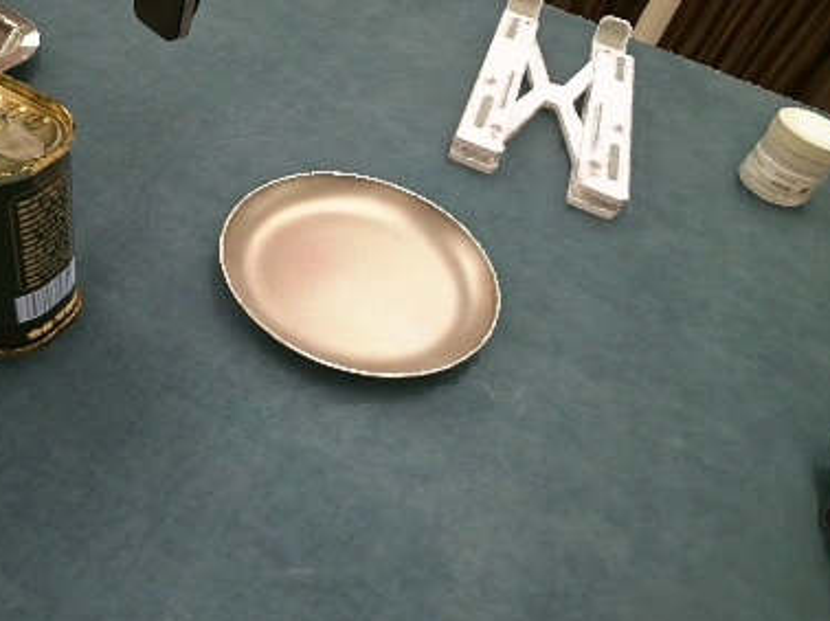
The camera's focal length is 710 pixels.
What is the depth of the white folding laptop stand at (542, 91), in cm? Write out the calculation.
Physical span ≈ 11.3 cm
Opposite edges: (481, 68), (631, 125)
Span in pixels = √((631 − 481)² + (125 − 68)²) = 160 px
Depth = focal length × physical span ÷ span in pixels = 710 × 11.3 ÷ 160 = 50.1 cm
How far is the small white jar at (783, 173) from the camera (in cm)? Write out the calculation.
Physical span ≈ 3.7 cm
Opposite edges: (769, 201), (796, 151)
Span in pixels = √((796 − 769)² + (201 − 151)²) = 57 px
Depth = focal length × physical span ÷ span in pixels = 710 × 3.7 ÷ 57 = 46.1 cm
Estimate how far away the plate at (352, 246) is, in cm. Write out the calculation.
Physical span ≈ 13.9 cm
Opposite edges: (222, 229), (496, 320)
Span in pixels = √((496 − 222)² + (320 − 229)²) = 289 px
Depth = focal length × physical span ÷ span in pixels = 710 × 13.9 ÷ 289 = 34.1 cm
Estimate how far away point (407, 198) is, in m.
0.391
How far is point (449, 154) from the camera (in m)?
0.447
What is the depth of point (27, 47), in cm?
40.3
